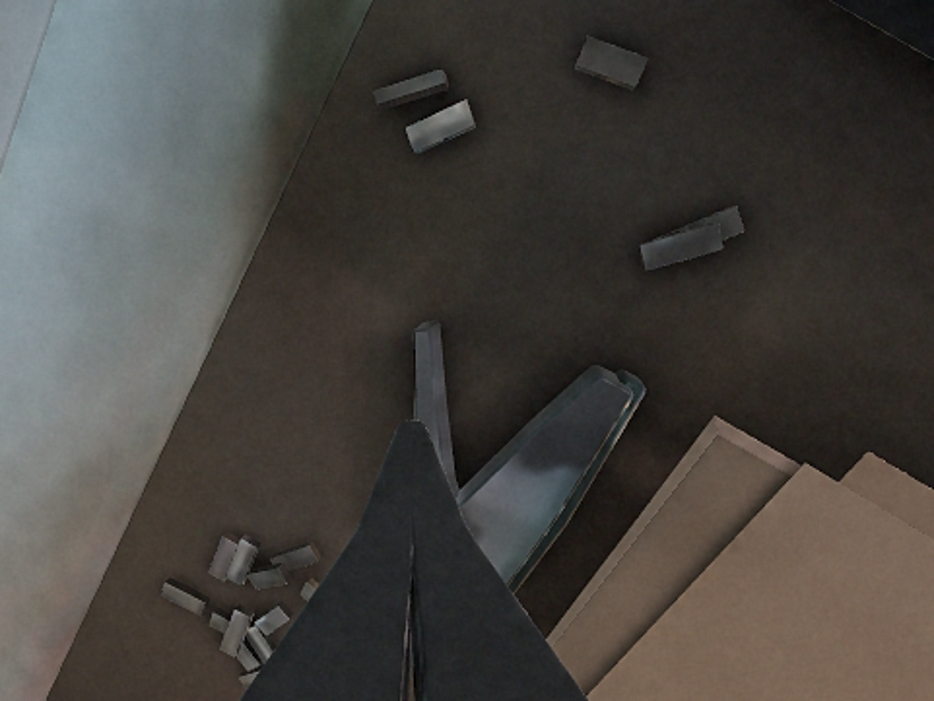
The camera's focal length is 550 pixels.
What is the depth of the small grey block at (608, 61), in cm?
18.0
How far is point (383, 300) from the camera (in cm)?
22.5
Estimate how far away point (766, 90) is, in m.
0.180
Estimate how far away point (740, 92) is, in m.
0.181
